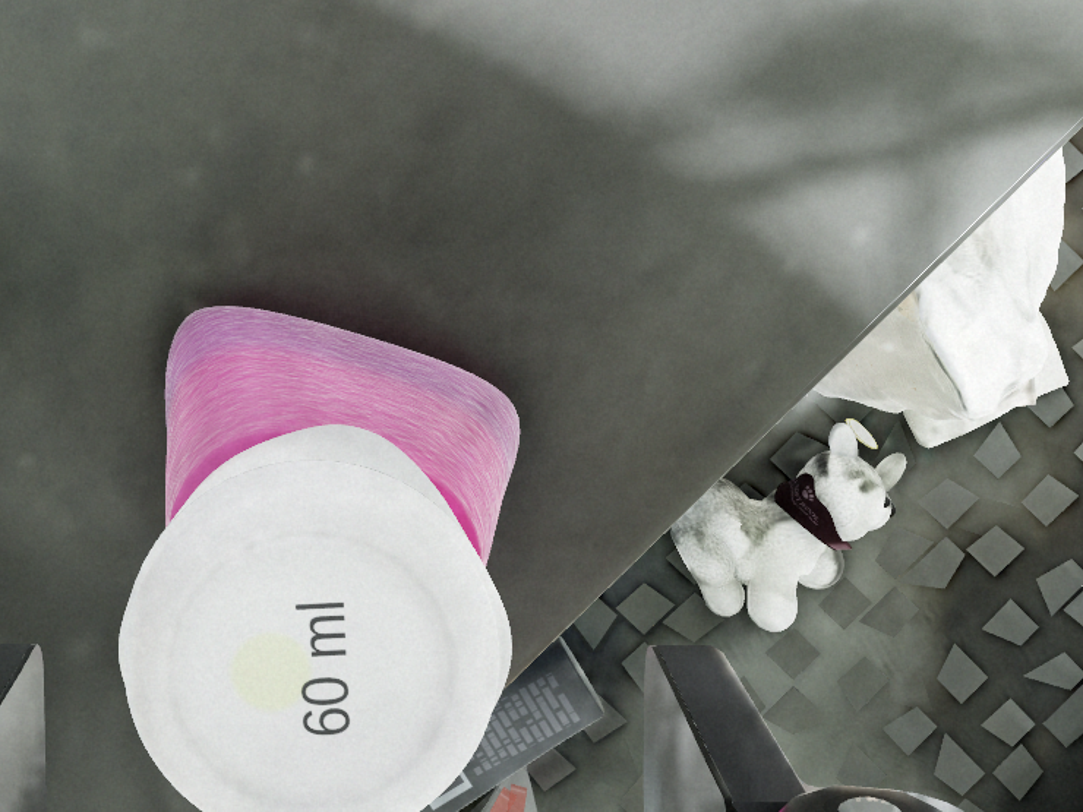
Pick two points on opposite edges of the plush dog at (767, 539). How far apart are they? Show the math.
True size ≈ 16.0 cm
Endpoints: (705, 599), (873, 440)
Size in the image = √((873 - 705)² + (599 - 440)²) = 231 px
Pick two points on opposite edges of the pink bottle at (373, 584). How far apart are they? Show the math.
True size ≈ 3.6 cm
Endpoints: (152, 546), (504, 608)
Size in the image = √((504 - 152)² + (608 - 546)²) = 357 px
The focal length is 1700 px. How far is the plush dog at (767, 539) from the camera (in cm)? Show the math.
Depth = focal length · true size / size in the image = 1700 · 16.0 / 231 = 117.7 cm
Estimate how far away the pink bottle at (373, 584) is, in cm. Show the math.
Depth = focal length · true size / size in the image = 1700 · 3.6 / 357 = 17.1 cm
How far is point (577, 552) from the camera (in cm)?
27.3
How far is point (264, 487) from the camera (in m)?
0.169
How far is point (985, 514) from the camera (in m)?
1.210
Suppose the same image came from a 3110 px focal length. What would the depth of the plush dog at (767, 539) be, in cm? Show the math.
Depth = focal length · true size / size in the image = 3110 · 16.0 / 231 = 215.4 cm
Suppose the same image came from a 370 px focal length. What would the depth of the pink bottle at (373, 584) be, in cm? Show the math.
Depth = focal length · true size / size in the image = 370 · 3.6 / 357 = 3.7 cm
